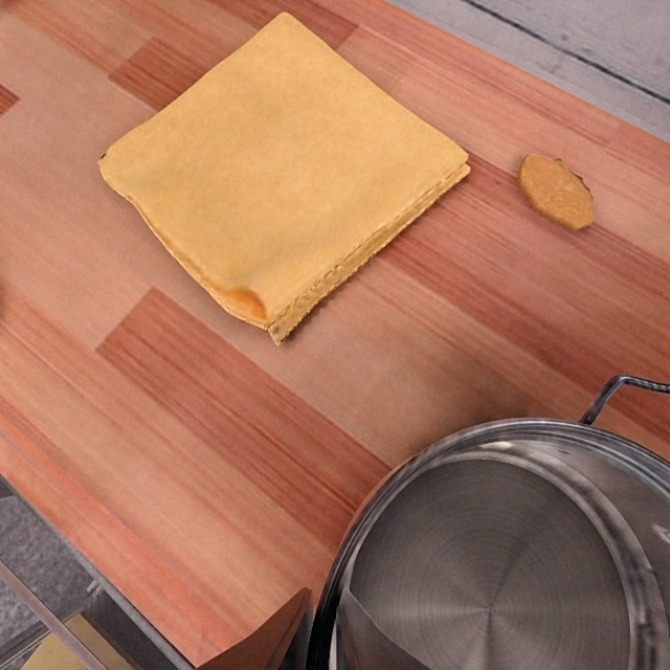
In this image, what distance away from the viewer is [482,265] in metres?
0.129

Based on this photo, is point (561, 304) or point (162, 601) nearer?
point (162, 601)

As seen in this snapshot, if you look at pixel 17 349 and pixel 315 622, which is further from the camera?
pixel 17 349

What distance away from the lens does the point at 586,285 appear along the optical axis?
0.126 metres

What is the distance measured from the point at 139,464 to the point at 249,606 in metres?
0.056

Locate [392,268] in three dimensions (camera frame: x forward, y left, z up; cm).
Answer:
(12.9, -2.1, 2.5)

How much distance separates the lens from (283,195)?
12.8 cm

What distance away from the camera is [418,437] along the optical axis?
115 millimetres

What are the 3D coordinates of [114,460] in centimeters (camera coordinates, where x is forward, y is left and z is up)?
(11.5, 7.3, -4.2)

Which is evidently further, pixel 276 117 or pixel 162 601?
pixel 276 117

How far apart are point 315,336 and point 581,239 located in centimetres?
10.8

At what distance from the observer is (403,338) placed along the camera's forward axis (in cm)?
12.3

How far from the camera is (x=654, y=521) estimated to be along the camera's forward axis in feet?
0.275

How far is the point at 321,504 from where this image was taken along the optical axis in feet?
0.362

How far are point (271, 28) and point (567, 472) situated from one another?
0.658ft

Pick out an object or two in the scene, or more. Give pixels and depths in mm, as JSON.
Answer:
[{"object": "yellow cloth", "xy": [282, 161], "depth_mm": 132}]

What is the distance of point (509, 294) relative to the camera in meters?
0.126

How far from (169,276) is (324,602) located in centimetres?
11.5
